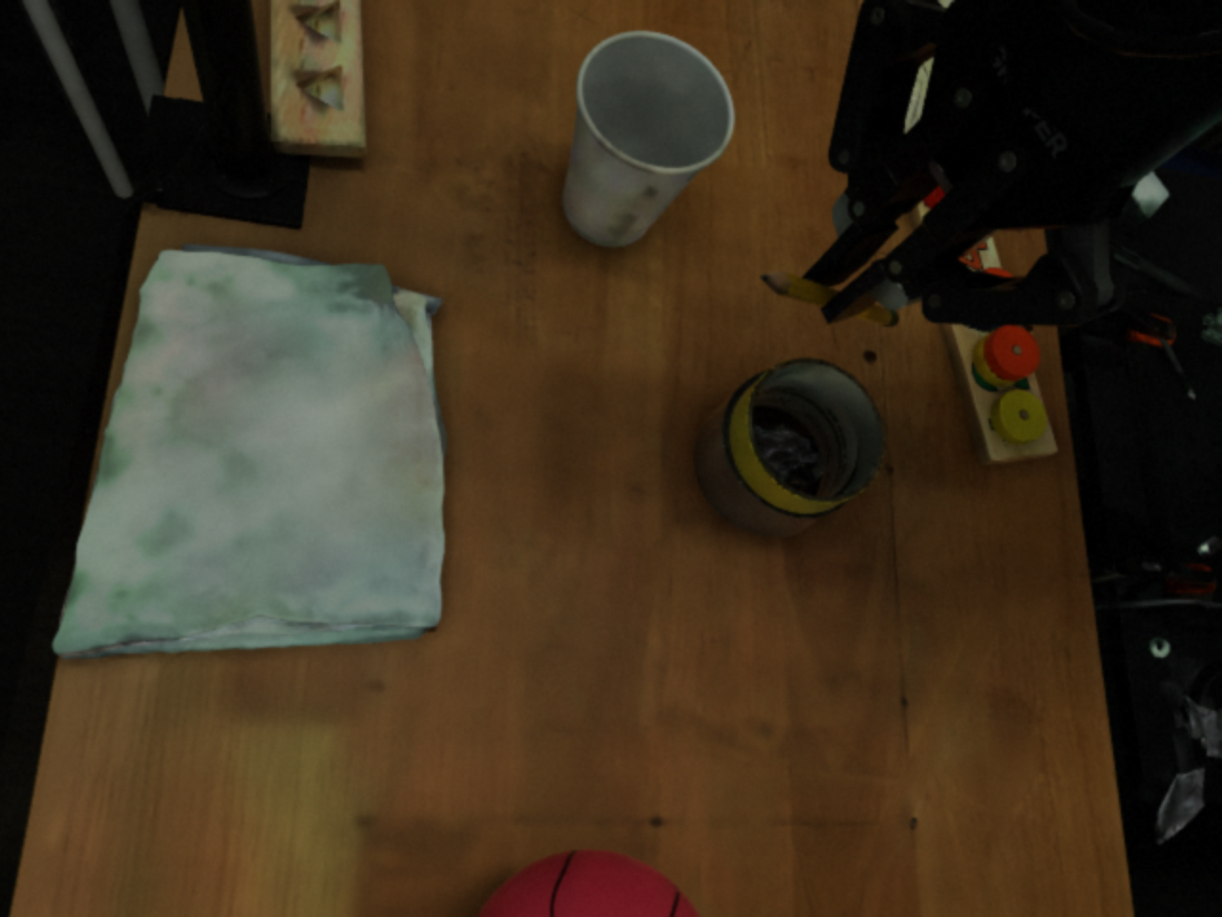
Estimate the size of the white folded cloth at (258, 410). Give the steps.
Actual size ~ 21.5 cm
Opposite edges: (245, 649), (268, 250)
Apparent size = sqrt((268 - 245)**2 + (649 - 250)**2) = 400 px
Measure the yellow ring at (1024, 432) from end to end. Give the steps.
Actual size ~ 3.5 cm
Opposite edges: (1006, 392), (1030, 442)
Apparent size = sqrt((1030 - 1006)**2 + (442 - 392)**2) = 55 px
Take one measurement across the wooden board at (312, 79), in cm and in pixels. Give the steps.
Actual size ~ 5.3 cm
Opposite edges: (271, 79), (364, 79)
Apparent size = 364 - 271 = 93 px
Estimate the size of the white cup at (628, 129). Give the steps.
Actual size ~ 11.9 cm
Opposite edges: (561, 199), (702, 55)
Apparent size = sqrt((702 - 561)**2 + (199 - 55)**2) = 202 px
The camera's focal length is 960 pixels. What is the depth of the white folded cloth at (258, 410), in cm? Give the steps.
Distance from the camera = focal length * actual size / apparent size = 960 * 21.5 / 400 = 51.6 cm
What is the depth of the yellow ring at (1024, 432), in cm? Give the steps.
Distance from the camera = focal length * actual size / apparent size = 960 * 3.5 / 55 = 61.1 cm
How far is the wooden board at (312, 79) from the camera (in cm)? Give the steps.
Distance from the camera = focal length * actual size / apparent size = 960 * 5.3 / 93 = 54.7 cm
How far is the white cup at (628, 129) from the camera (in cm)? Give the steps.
Distance from the camera = focal length * actual size / apparent size = 960 * 11.9 / 202 = 56.6 cm
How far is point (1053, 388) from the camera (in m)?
0.662
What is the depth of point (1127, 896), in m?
0.567
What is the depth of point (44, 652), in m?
1.212
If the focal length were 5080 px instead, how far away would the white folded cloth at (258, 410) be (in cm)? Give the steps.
Distance from the camera = focal length * actual size / apparent size = 5080 * 21.5 / 400 = 273.1 cm
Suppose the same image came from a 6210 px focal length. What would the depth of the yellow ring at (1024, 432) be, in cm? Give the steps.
Distance from the camera = focal length * actual size / apparent size = 6210 * 3.5 / 55 = 395.2 cm
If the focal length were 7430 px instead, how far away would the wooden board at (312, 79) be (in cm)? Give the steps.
Distance from the camera = focal length * actual size / apparent size = 7430 * 5.3 / 93 = 423.4 cm
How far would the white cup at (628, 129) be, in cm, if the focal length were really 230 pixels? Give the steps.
Distance from the camera = focal length * actual size / apparent size = 230 * 11.9 / 202 = 13.5 cm
